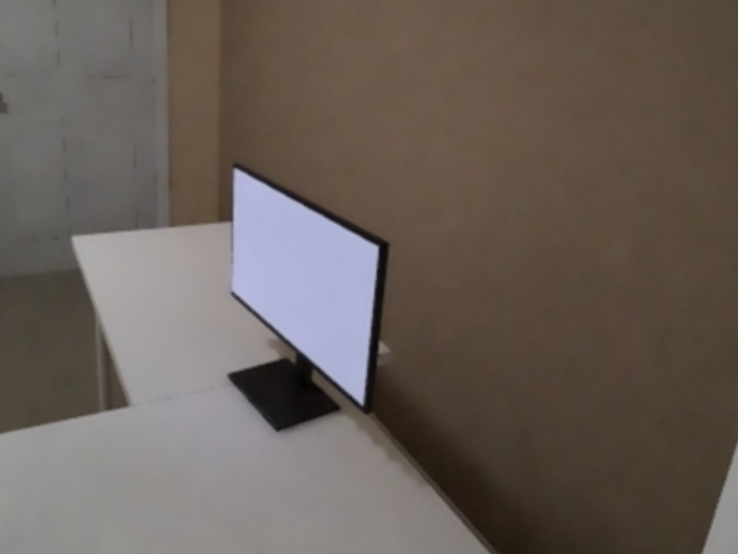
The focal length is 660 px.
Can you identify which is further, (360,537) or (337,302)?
(337,302)

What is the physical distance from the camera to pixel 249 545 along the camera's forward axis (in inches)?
40.38

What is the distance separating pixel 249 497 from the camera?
1.116m

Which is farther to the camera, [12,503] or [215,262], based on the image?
[215,262]

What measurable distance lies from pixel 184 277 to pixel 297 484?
90.0 centimetres

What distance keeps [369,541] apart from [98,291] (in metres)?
1.072

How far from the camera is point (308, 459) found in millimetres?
1217

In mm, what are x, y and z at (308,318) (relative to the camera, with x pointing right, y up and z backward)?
(-117, -79, -1268)

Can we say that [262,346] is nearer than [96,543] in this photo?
No

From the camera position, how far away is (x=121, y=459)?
1.169 m

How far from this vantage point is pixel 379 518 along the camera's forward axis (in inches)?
43.38

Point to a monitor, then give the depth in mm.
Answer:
(308, 281), 1245 mm

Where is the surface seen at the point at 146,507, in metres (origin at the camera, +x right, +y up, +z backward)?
(-0.357, -0.367, -1.075)

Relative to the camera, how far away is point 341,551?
1033 millimetres

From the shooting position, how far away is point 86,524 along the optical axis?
1.031 m

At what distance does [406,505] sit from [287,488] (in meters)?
0.202

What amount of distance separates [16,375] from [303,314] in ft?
6.246

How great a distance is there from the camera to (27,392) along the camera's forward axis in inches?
100.43
